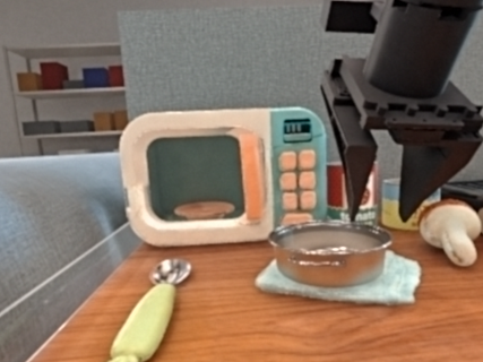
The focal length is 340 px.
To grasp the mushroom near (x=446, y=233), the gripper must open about 0.059 m.
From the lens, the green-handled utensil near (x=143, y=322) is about 0.198 m away.
